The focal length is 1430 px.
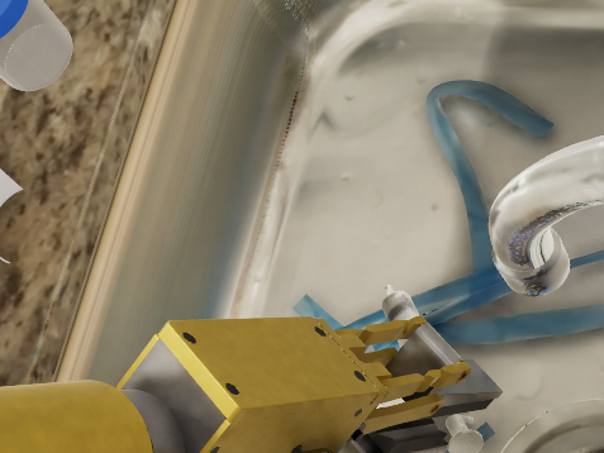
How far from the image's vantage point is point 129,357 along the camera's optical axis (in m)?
0.709

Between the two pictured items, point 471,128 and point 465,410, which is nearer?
point 465,410

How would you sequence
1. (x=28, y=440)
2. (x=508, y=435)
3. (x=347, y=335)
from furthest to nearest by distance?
(x=508, y=435), (x=347, y=335), (x=28, y=440)

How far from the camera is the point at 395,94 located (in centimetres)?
81.3

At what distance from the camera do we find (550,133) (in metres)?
0.768

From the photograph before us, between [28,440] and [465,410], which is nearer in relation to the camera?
[28,440]

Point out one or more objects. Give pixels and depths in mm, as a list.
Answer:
- blue strip (597, 315): 709 mm
- syringe (457, 440): 623 mm

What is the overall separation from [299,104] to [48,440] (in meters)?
0.459

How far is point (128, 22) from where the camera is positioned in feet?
2.274

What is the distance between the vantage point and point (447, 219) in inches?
30.34

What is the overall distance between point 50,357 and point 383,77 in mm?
280

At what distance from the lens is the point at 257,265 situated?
0.795m

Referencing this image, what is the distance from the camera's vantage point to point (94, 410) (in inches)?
16.46

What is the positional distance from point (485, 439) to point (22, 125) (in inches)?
10.77

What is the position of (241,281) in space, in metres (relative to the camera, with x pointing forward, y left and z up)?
(0.790, 0.034, -0.030)

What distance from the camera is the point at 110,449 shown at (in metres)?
0.414

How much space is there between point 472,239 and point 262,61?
161 millimetres

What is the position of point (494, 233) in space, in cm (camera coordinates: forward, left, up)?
(37.4, -5.0, -0.2)
